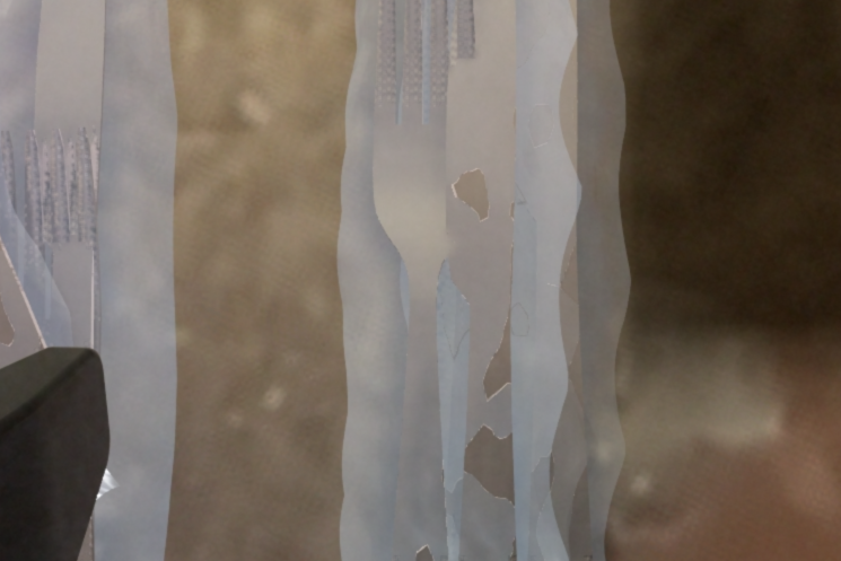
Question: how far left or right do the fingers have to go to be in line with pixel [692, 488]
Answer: Best guess: 25 millimetres right.

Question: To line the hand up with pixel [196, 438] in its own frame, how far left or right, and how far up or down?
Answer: The gripper should go 74 millimetres left and 84 millimetres down.

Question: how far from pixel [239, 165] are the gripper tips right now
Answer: 181 millimetres away.

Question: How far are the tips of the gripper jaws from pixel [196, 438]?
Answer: Approximately 173 millimetres.

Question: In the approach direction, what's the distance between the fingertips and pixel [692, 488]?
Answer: Roughly 128 millimetres.

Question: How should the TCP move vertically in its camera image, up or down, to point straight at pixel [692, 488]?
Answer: In the picture, down.

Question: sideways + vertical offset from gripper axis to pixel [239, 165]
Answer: Shift 69 millimetres left and 37 millimetres down.

